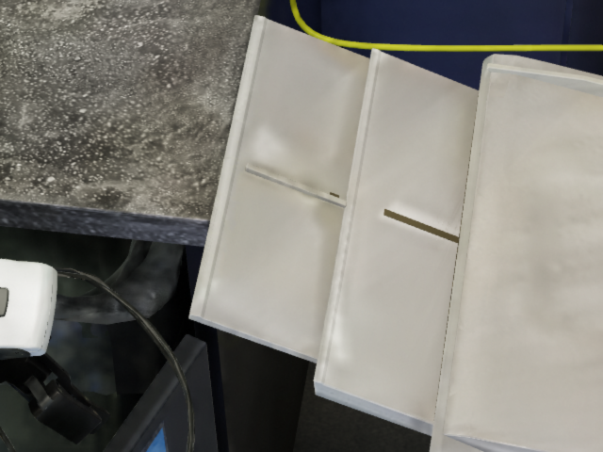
Order the spot at pixel [224, 314] and the spot at pixel [403, 22] by distance to the camera: which is closest?
Answer: the spot at pixel [224, 314]
Order the spot at pixel [266, 246] and the spot at pixel [197, 377] by distance to the camera: which is closest?
Answer: the spot at pixel [266, 246]
Give me the depth of the spot at pixel [264, 68]. (in m)
Answer: 1.65 m
I'm wondering how far the spot at pixel [260, 42] is from the spot at pixel [126, 120]. (in m)
Answer: 0.13 m
Find the distance between the spot at pixel [260, 42] and the camera. (in m)
Answer: 1.66 m
How far is the spot at pixel [126, 120] from me, looking through this camera? (in m)
Answer: 1.71 m
need distance the spot at pixel [224, 314] to the spot at pixel [266, 246]
(in m)
Answer: 0.07 m
